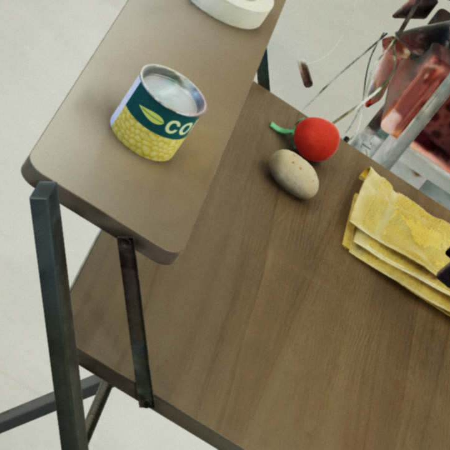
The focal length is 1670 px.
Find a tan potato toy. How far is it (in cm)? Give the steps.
Position in the image: (286, 167)
Endpoints: (274, 153), (314, 194)
Apparent size = sqrt((314 - 274)**2 + (194 - 153)**2) = 57 px
True size ~ 6.2 cm
Depth = focal length * true size / apparent size = 1670 * 6.2 / 57 = 181.6 cm
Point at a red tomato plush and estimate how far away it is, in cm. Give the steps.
Position in the image: (319, 137)
Endpoints: (293, 147), (321, 118)
Apparent size = sqrt((321 - 293)**2 + (147 - 118)**2) = 40 px
True size ~ 4.8 cm
Depth = focal length * true size / apparent size = 1670 * 4.8 / 40 = 200.4 cm
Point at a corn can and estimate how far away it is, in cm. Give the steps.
Position in the image: (177, 107)
Endpoints: (126, 92), (188, 133)
Apparent size = sqrt((188 - 126)**2 + (133 - 92)**2) = 74 px
True size ~ 6.3 cm
Depth = focal length * true size / apparent size = 1670 * 6.3 / 74 = 142.2 cm
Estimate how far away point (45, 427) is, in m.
2.428
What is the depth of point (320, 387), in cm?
158.6
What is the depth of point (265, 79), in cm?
197.4
